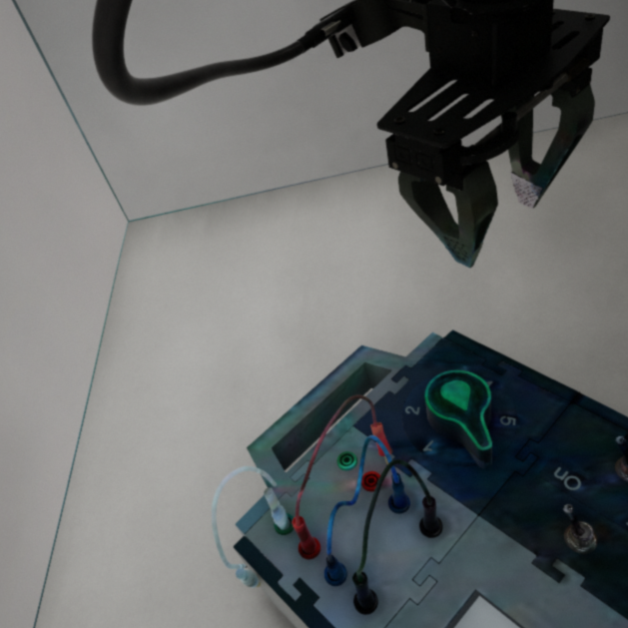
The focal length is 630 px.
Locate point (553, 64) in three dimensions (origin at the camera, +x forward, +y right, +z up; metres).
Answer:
(0.320, 0.122, 0.127)

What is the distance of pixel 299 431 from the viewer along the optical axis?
445mm

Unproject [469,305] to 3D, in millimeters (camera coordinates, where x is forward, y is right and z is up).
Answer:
(597, 148, 9)

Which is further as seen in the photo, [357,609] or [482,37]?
[357,609]

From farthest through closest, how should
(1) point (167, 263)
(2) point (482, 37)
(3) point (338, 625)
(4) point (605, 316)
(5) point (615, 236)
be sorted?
(1) point (167, 263)
(5) point (615, 236)
(4) point (605, 316)
(3) point (338, 625)
(2) point (482, 37)

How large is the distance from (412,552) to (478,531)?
0.040 meters

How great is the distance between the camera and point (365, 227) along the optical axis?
2.356 ft

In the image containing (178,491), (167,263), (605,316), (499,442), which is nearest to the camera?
(499,442)

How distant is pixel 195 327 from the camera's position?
0.657 metres

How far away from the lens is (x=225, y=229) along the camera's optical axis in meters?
0.776

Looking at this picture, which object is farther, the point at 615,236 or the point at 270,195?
the point at 270,195

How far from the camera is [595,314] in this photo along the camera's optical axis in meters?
0.557

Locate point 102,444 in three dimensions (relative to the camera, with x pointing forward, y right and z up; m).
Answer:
(0.571, -0.193, -0.119)

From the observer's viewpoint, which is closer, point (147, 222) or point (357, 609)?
point (357, 609)

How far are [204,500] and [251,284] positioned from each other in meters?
0.260

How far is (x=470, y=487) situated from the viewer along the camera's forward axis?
37.9cm

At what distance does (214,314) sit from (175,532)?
245 millimetres

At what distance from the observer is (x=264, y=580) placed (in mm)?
367

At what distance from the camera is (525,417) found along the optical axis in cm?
40.5

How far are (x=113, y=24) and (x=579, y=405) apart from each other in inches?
13.71

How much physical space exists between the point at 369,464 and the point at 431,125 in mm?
216

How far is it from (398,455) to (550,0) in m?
0.272

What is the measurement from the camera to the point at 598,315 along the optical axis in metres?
0.555
